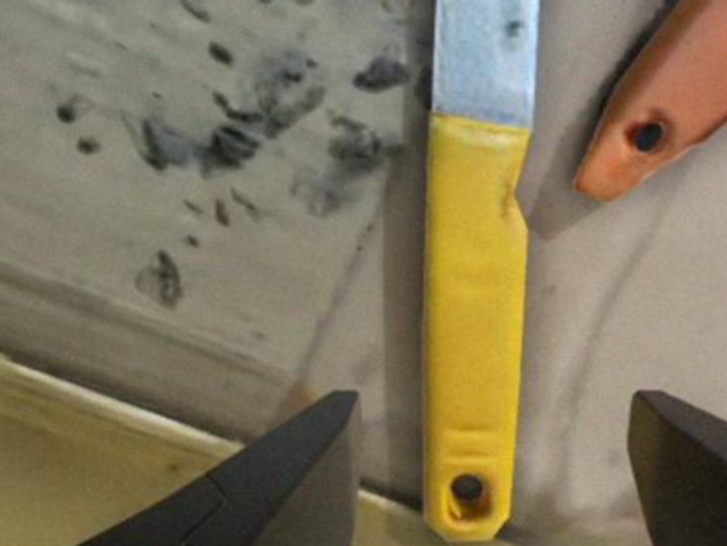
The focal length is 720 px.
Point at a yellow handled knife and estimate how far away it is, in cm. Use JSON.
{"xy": [491, 304], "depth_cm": 16.2}
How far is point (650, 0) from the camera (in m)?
0.147
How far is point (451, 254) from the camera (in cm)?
15.7
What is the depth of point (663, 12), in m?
0.148
